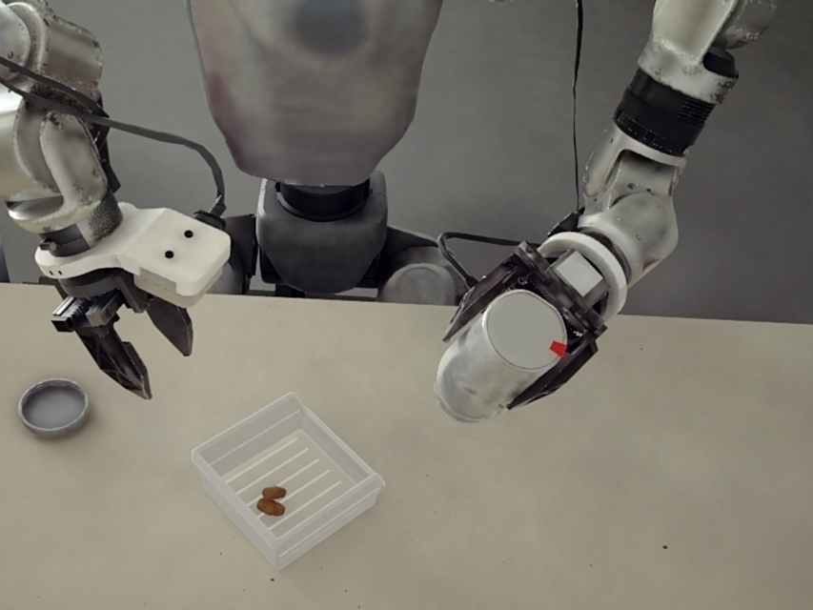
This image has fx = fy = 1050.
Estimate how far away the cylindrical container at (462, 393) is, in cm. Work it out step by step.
True size: about 5.0 cm
Edges: (468, 328), (527, 387)
Size in the image = sqrt((527 - 468)^2 + (387 - 328)^2) = 83 px
Depth = focal length * true size / size in the image = 1050 * 5.0 / 83 = 63.3 cm
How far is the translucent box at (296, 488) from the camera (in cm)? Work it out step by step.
True size: about 10.2 cm
Edges: (247, 417), (329, 535)
Size in the image = sqrt((329 - 247)^2 + (535 - 417)^2) = 144 px
Depth = focal length * true size / size in the image = 1050 * 10.2 / 144 = 74.4 cm
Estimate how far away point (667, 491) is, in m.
0.791
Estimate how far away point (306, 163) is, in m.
0.967
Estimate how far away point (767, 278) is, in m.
2.180
